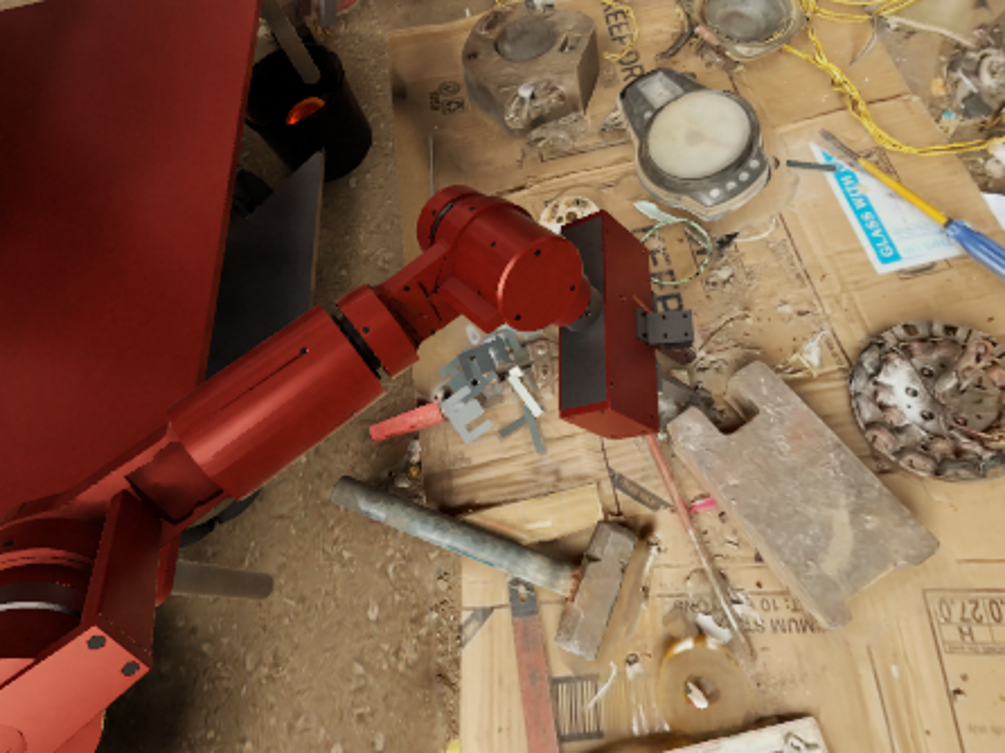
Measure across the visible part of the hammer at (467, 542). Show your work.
Real span ~ 26.6 cm
Endpoints: (331, 494), (617, 597)
Apparent span = sqrt((617 - 331)**2 + (597 - 494)**2) = 304 px
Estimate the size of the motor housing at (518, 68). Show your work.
Real span ~ 16.6 cm
Endpoints: (464, 90), (596, 37)
Apparent span = sqrt((596 - 464)**2 + (90 - 37)**2) = 142 px
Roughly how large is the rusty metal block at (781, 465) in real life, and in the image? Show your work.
Real span ~ 19.2 cm
Endpoints: (723, 393), (875, 581)
Apparent span = sqrt((875 - 723)**2 + (581 - 393)**2) = 242 px
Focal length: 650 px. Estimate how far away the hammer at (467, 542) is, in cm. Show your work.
Depth = focal length * real span / apparent span = 650 * 26.6 / 304 = 56.9 cm
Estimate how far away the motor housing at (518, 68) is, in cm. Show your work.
Depth = focal length * real span / apparent span = 650 * 16.6 / 142 = 76.0 cm
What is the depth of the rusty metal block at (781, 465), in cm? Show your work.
Depth = focal length * real span / apparent span = 650 * 19.2 / 242 = 51.6 cm
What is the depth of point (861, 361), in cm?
56.6
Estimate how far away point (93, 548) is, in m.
0.273
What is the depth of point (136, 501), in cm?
30.6
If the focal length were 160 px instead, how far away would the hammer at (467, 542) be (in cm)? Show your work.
Depth = focal length * real span / apparent span = 160 * 26.6 / 304 = 14.0 cm
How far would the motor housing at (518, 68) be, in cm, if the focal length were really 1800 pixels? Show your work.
Depth = focal length * real span / apparent span = 1800 * 16.6 / 142 = 210.4 cm
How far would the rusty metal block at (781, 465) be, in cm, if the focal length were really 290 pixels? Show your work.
Depth = focal length * real span / apparent span = 290 * 19.2 / 242 = 23.0 cm
